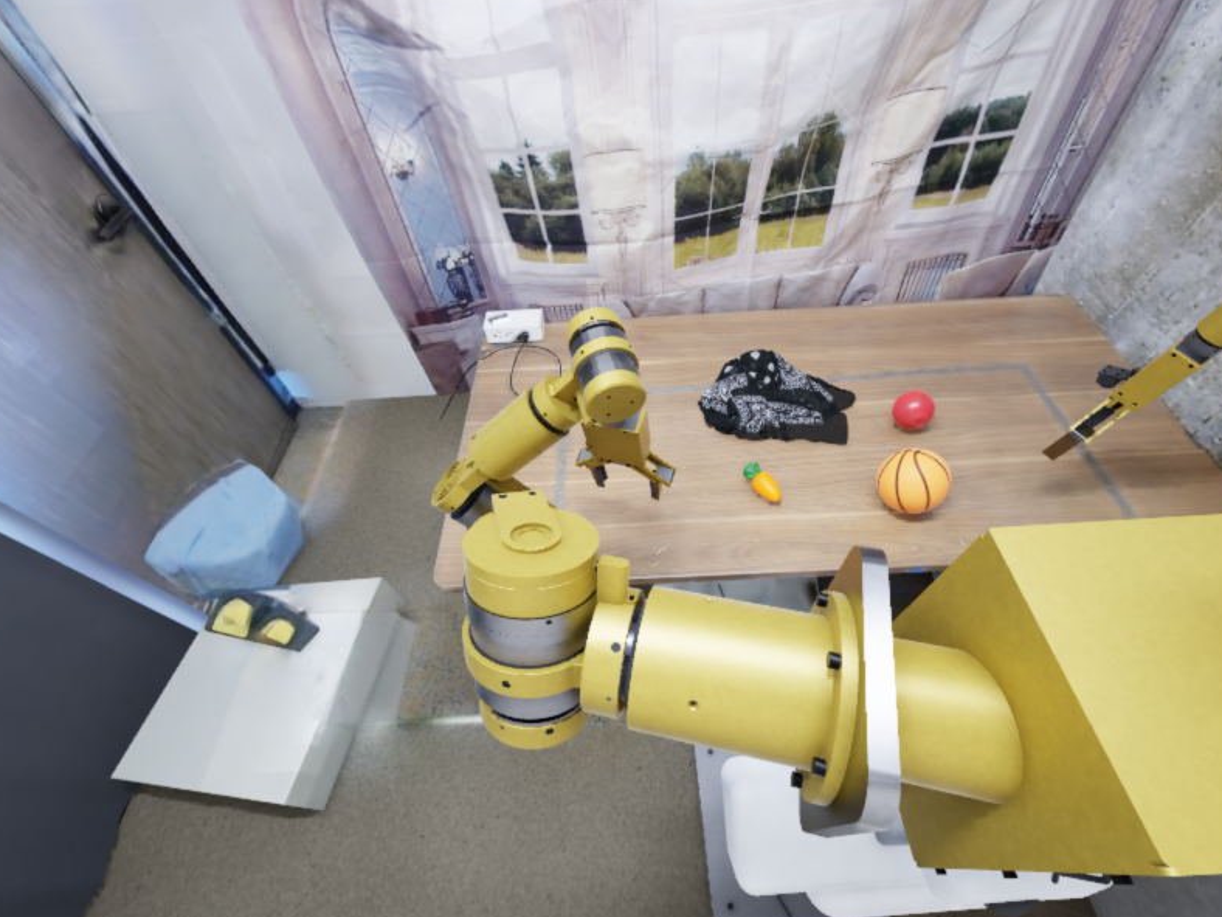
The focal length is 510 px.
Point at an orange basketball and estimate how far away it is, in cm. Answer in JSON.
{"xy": [929, 474], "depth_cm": 86.3}
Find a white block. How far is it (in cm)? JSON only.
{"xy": [284, 745], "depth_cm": 139.8}
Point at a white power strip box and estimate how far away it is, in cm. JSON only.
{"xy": [523, 325], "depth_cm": 124.2}
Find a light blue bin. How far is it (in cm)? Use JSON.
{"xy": [222, 523], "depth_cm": 166.9}
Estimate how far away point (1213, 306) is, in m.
0.978
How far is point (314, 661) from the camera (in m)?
1.527
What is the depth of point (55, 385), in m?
1.411
